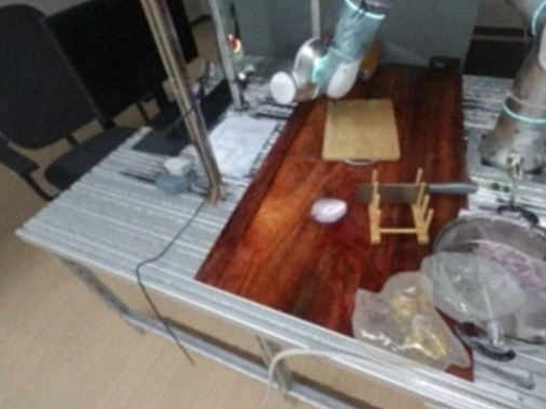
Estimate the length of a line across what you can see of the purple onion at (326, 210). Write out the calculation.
True span ≈ 8.3 cm
Edge pixels: (313, 205), (342, 216)
Span in pixels = √((342 - 313)² + (216 - 205)²) = 31 px
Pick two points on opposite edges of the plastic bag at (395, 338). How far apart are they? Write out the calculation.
True span ≈ 15.1 cm
Edge pixels: (369, 354), (438, 313)
Span in pixels = √((438 - 369)² + (354 - 313)²) = 80 px
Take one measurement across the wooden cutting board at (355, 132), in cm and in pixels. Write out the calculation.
True span ≈ 23.5 cm
Edge pixels: (324, 133), (396, 131)
Span in pixels = √((396 - 324)² + (133 - 131)²) = 72 px
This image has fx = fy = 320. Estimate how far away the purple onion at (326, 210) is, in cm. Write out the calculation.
Depth = focal length · true span / span in pixels = 320 · 8.3 / 31 = 85.7 cm
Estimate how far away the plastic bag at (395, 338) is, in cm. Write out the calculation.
Depth = focal length · true span / span in pixels = 320 · 15.1 / 80 = 60.4 cm
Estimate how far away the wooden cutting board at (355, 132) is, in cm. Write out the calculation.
Depth = focal length · true span / span in pixels = 320 · 23.5 / 72 = 104.4 cm
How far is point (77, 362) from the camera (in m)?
1.371
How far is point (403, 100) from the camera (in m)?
1.232
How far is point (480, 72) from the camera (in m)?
1.454
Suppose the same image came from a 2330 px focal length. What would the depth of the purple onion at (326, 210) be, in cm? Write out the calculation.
Depth = focal length · true span / span in pixels = 2330 · 8.3 / 31 = 623.8 cm
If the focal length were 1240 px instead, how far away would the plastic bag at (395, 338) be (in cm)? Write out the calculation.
Depth = focal length · true span / span in pixels = 1240 · 15.1 / 80 = 234.1 cm
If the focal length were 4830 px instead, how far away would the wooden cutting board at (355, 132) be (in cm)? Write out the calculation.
Depth = focal length · true span / span in pixels = 4830 · 23.5 / 72 = 1576.5 cm
